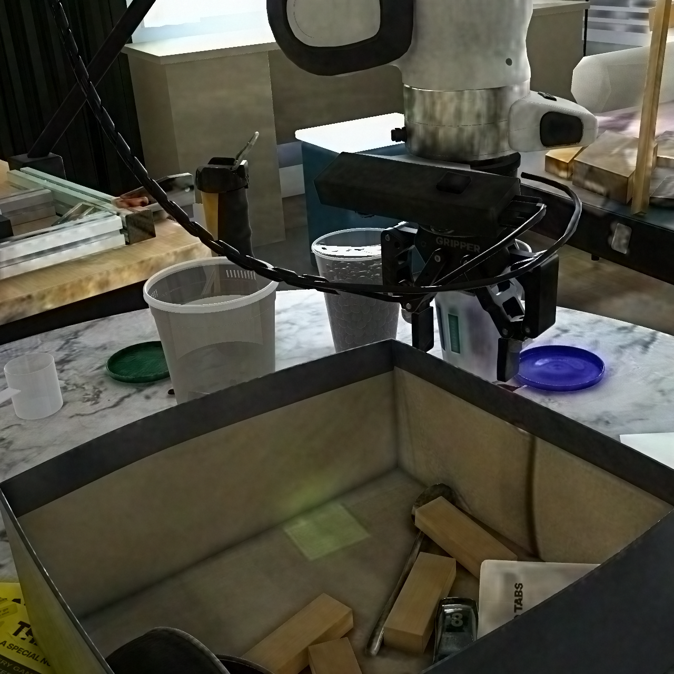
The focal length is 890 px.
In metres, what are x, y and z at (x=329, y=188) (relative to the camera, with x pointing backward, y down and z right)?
(-0.599, -0.100, -0.005)

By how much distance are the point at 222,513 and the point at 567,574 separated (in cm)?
24.5

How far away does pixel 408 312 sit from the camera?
0.718m

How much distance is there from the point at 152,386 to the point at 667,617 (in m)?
0.554

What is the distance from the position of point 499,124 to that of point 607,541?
277 millimetres

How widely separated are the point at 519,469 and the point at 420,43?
0.289 metres

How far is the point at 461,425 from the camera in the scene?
638 millimetres

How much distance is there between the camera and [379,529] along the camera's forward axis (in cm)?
65.0

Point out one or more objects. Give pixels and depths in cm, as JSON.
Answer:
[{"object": "wooden block", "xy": [417, 591], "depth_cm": 56.6}, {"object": "white plastic scoop", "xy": [44, 389], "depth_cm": 83.8}, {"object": "blue lid", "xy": [580, 370], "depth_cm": 85.5}]

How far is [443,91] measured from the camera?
1.910 ft

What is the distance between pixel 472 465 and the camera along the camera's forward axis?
0.639 meters

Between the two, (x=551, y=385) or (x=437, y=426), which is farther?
(x=551, y=385)

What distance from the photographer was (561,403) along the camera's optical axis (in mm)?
807

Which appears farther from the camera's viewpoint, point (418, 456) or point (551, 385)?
point (551, 385)

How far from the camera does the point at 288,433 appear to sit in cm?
65.0

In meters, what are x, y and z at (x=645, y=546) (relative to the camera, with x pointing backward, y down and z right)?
(-0.447, 0.105, 0.155)

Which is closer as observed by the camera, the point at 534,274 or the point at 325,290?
the point at 325,290

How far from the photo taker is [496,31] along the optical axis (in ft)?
1.856
